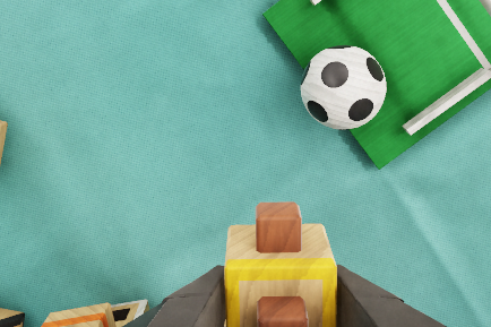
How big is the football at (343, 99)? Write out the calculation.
True size: about 4.2 cm
Edge pixels: (343, 45), (343, 129)
Apparent size = 129 - 45 = 84 px
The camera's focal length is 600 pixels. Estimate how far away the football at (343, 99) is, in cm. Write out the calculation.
Distance from the camera = focal length * true size / apparent size = 600 * 4.2 / 84 = 30.0 cm
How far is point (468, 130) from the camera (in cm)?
34.8
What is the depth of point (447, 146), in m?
0.349
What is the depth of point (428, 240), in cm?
36.0
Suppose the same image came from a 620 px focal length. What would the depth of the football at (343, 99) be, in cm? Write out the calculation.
Distance from the camera = focal length * true size / apparent size = 620 * 4.2 / 84 = 31.0 cm
